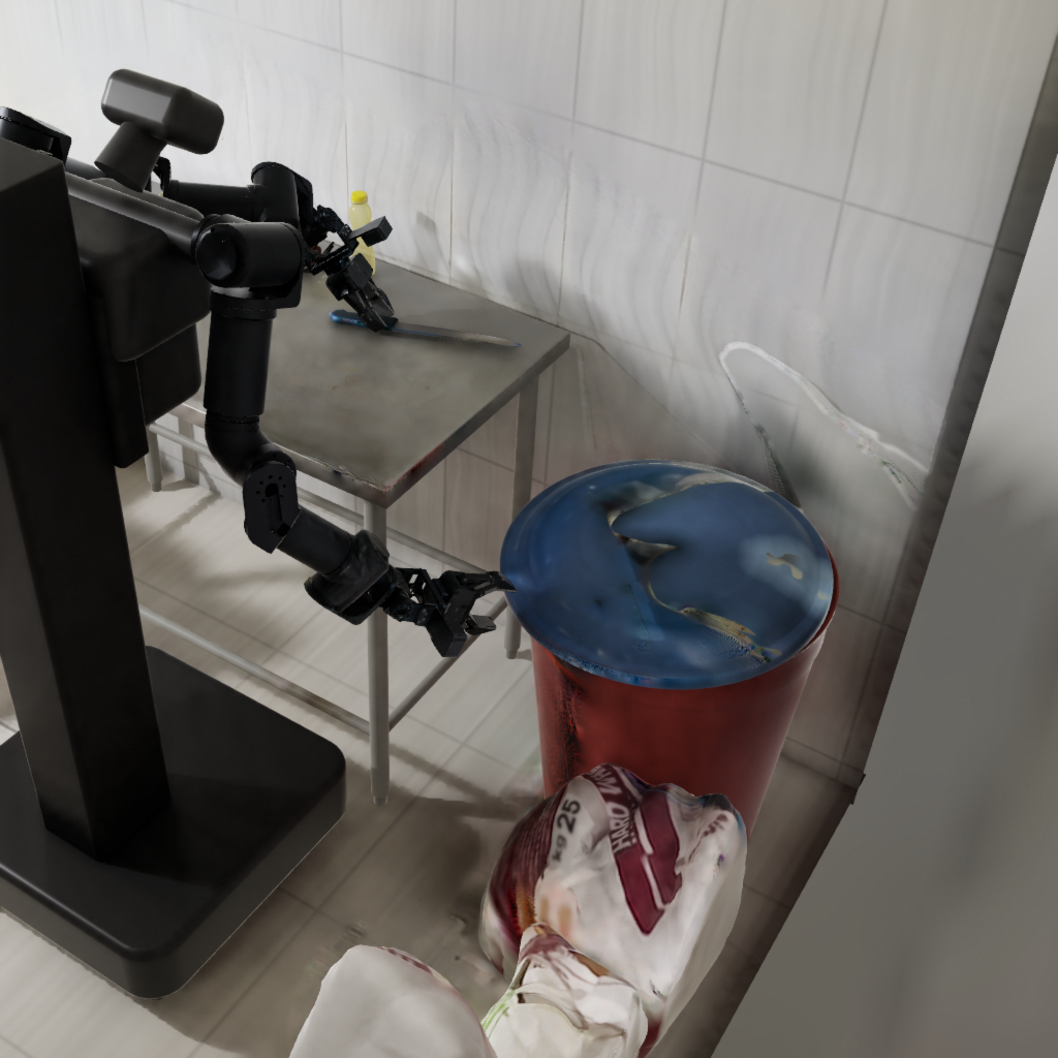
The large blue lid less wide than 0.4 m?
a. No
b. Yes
a
